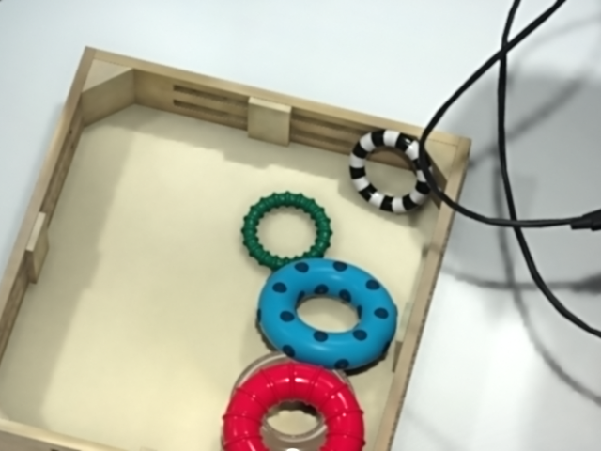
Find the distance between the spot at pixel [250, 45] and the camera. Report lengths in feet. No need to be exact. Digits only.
7

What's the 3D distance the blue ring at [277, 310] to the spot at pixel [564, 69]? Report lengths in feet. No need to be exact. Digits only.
1

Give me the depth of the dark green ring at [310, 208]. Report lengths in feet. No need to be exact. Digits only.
7

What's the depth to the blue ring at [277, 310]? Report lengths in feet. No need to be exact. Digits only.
6

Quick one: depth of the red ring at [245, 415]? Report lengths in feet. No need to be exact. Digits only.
6

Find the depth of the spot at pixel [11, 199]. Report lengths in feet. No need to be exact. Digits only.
7

